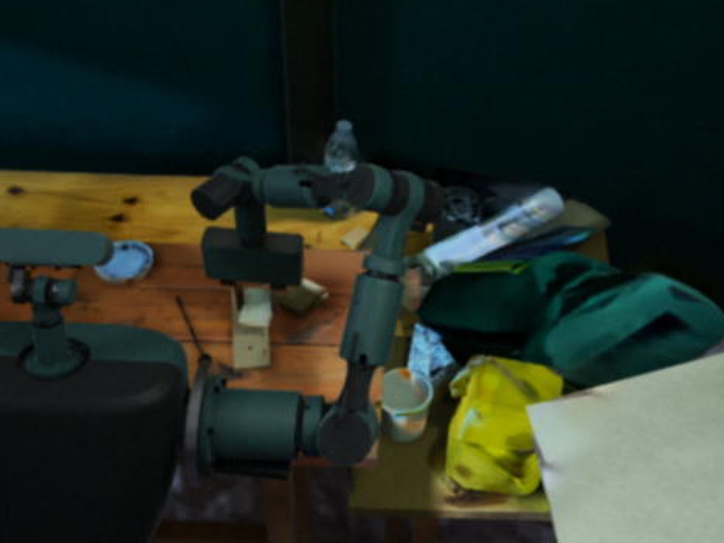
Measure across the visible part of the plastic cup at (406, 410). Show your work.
Physical size ≈ 12.4 cm
Edge pixels: (406, 368), (406, 442)
Size in the image = 442 − 368 = 74 px
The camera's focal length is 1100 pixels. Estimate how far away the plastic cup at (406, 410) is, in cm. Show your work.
Depth = focal length × physical size ÷ size in the image = 1100 × 12.4 ÷ 74 = 184.3 cm
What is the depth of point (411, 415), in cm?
181.8
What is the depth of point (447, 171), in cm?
236.5
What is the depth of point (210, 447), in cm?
147.2
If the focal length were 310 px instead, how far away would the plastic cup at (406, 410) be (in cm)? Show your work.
Depth = focal length × physical size ÷ size in the image = 310 × 12.4 ÷ 74 = 51.9 cm
